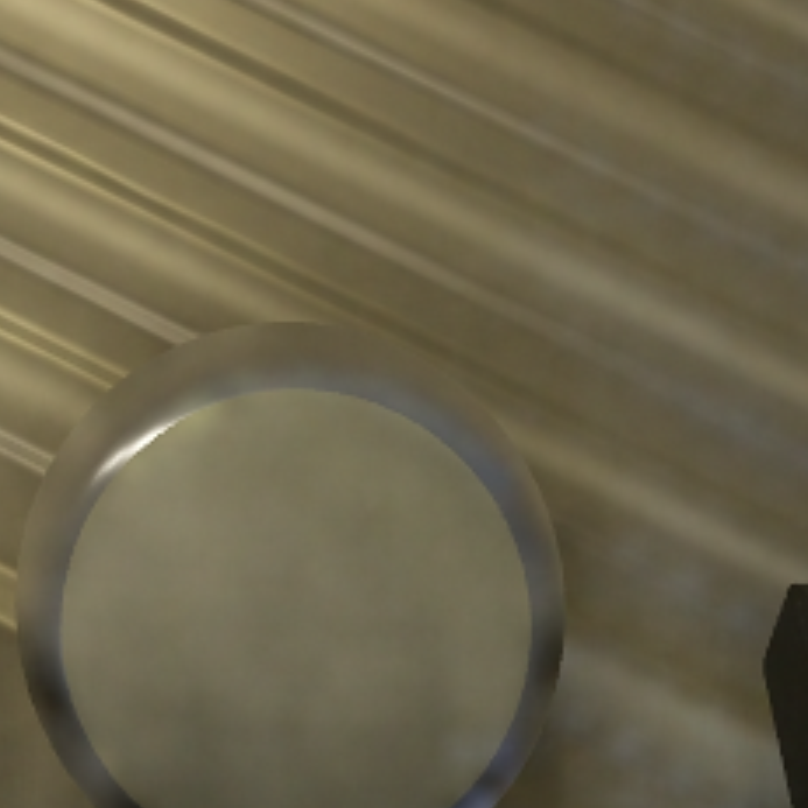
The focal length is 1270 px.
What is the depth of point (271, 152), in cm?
17.1
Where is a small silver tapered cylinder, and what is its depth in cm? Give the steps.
Location: (330, 508)
Edges: (14, 608), (566, 608)
Apparent size = 566 - 14 = 552 px
True size ~ 5.0 cm
Depth = focal length * true size / apparent size = 1270 * 5.0 / 552 = 11.5 cm
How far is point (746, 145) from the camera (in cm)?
17.2
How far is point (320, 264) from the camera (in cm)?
17.1
